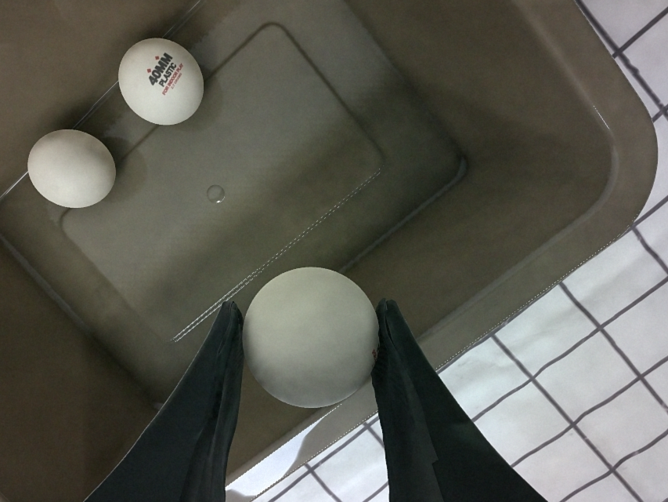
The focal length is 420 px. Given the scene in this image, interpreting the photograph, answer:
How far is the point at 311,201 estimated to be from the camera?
0.237 meters

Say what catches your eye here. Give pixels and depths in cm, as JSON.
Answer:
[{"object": "white table tennis ball", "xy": [321, 320], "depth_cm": 10.6}]

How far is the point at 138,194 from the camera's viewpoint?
23.5cm

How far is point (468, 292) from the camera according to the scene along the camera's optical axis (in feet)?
0.527

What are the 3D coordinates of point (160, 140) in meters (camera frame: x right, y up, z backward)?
(-0.098, 0.062, -0.230)

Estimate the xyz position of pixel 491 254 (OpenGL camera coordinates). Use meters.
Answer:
(0.061, -0.001, -0.169)

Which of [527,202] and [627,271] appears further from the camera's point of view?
[627,271]

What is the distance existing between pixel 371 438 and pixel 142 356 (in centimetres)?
15.3

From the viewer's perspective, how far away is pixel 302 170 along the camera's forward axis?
234 millimetres

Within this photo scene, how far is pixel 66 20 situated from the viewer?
17.8 cm

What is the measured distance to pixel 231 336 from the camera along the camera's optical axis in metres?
0.111

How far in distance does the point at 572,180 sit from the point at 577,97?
3.2 centimetres

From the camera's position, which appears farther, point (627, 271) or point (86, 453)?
point (627, 271)

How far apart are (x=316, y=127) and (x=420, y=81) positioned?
0.058 meters

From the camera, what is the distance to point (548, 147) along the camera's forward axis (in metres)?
0.175

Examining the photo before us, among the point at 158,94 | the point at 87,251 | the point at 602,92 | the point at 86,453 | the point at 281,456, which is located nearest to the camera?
the point at 602,92

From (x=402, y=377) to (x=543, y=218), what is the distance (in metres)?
0.099

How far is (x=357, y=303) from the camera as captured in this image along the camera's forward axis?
11.4 cm
